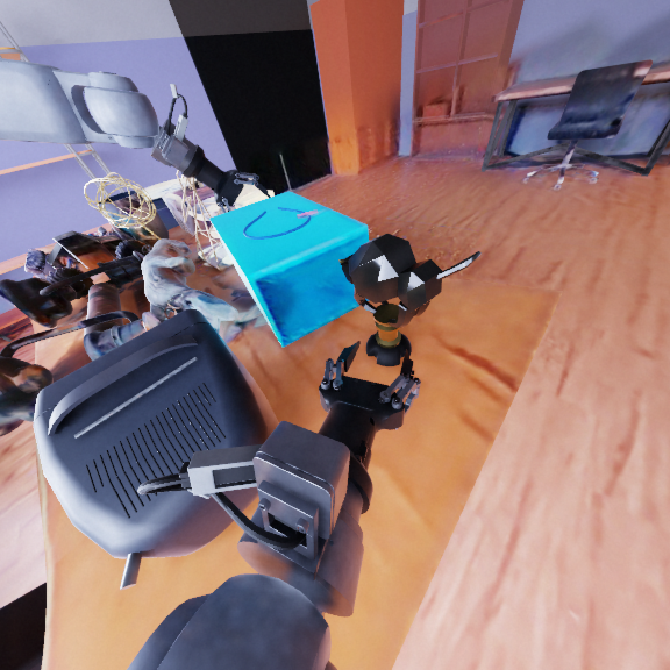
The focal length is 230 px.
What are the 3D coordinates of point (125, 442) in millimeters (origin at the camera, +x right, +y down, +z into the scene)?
(-186, 93, 217)

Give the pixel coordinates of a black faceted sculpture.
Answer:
(391, 259)

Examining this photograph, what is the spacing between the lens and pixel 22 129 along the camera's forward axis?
0.351 meters

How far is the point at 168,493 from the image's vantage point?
207 mm

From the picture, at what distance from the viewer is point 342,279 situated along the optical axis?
0.420 m

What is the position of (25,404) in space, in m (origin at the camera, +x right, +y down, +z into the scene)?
(-0.511, 0.109, 0.400)

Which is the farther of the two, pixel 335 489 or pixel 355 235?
pixel 355 235

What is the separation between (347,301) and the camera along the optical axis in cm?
45.9

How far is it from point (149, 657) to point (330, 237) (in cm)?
40.1

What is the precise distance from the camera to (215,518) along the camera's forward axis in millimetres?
246

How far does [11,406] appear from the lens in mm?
384

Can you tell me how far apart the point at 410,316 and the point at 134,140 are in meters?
0.569

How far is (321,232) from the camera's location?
38.7 centimetres

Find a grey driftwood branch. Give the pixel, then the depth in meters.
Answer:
(164, 278), 0.533 meters

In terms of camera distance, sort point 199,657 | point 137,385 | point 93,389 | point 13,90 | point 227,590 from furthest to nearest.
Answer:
point 13,90, point 137,385, point 93,389, point 227,590, point 199,657

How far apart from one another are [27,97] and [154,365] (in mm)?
480

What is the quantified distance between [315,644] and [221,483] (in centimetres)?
7.7

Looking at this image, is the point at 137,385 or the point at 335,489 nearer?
the point at 335,489

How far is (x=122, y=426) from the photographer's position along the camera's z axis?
223 mm

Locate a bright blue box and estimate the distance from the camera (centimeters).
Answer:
(319, 296), 41.5 centimeters
